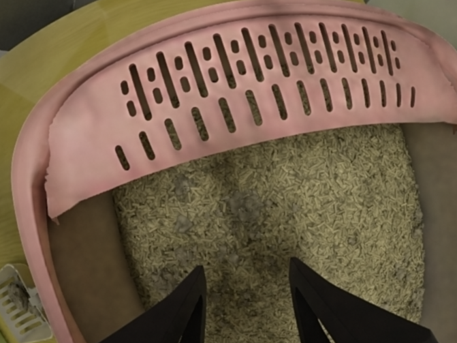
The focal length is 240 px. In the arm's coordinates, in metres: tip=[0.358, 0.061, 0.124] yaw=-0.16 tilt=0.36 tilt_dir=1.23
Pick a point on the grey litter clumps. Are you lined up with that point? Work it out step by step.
Grey litter clumps: pixel (19, 301)
Where the gripper would land: (238, 234)
Offset right in the image ≈ -0.278 m
Offset up in the image ≈ -0.089 m
Image right, in the arm's axes = (cos(yaw), sin(yaw)) = (cos(-0.16), sin(-0.16)) = (0.987, -0.159)
Image up, in the arm's axes = (-sin(yaw), cos(yaw)) = (0.159, 0.987)
Move = offset right * image right + offset up * image up = -0.278 * (0.987, -0.159) + (-0.089) * (0.159, 0.987) = (-0.289, -0.044) m
Goal = tip + move = (0.358, 0.061) + (-0.289, -0.044) = (0.069, 0.017) m
Length of the move = sqrt((-0.289)^2 + (-0.044)^2) = 0.292 m
Lined up (within 0.02 m)? 0.292 >= 0.02, so no
